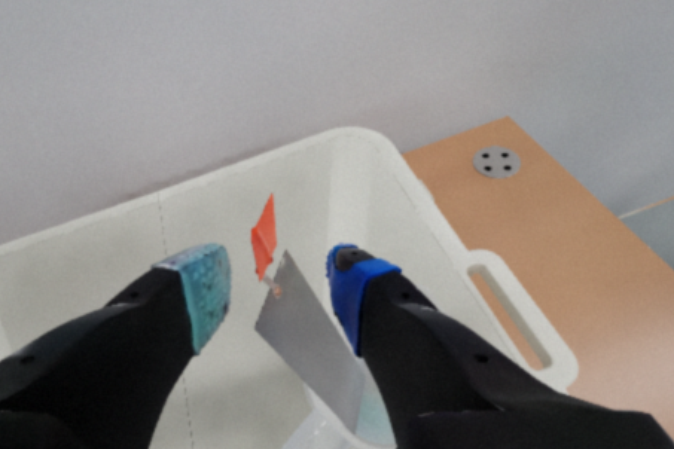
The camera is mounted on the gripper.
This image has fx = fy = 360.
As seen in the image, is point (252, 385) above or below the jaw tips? below
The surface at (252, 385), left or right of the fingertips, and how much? 3.1 cm left
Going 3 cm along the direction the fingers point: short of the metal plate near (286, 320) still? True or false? false
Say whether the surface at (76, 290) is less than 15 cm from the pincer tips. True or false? false
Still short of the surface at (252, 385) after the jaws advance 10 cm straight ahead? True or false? false
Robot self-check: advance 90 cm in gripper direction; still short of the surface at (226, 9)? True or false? false
